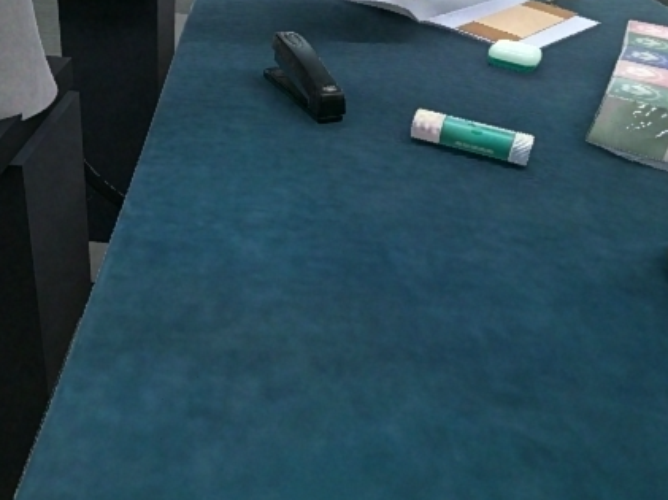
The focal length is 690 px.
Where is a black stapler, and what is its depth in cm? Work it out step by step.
Position in the image: (310, 73)
Opposite edges: (289, 99), (322, 61)
Span in the image = sqrt((322 - 289)^2 + (99 - 61)^2) = 50 px
Actual span ≈ 4.6 cm
Distance = focal length * actual span / span in the image = 690 * 4.6 / 50 = 63.5 cm
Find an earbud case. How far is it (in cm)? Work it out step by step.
Position in the image: (527, 57)
Opposite edges: (488, 49), (539, 61)
Span in the image = sqrt((539 - 488)^2 + (61 - 49)^2) = 52 px
Actual span ≈ 5.3 cm
Distance = focal length * actual span / span in the image = 690 * 5.3 / 52 = 70.3 cm
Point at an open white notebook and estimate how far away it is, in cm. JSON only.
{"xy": [454, 13], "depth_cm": 89.7}
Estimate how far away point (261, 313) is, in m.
0.38
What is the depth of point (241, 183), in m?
0.50
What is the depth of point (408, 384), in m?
0.34
